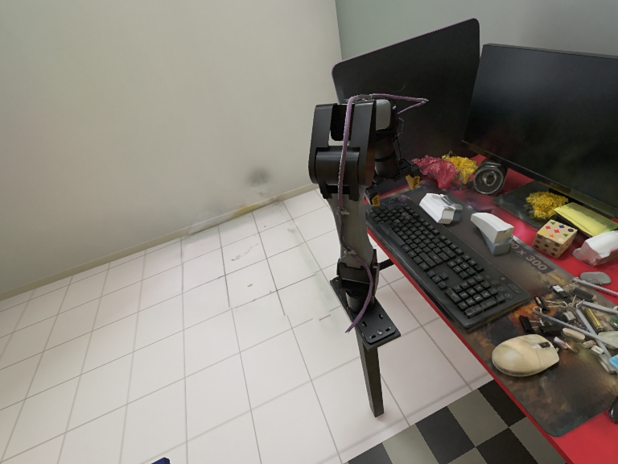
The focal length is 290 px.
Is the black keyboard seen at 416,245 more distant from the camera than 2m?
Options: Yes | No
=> No
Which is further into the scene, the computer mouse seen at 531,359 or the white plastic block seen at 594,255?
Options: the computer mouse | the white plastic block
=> the white plastic block
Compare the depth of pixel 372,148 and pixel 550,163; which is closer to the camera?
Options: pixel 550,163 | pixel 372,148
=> pixel 372,148
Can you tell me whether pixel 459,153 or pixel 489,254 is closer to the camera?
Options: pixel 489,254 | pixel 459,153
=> pixel 489,254
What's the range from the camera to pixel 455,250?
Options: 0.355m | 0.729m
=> 0.729m
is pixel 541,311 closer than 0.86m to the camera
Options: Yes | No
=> Yes
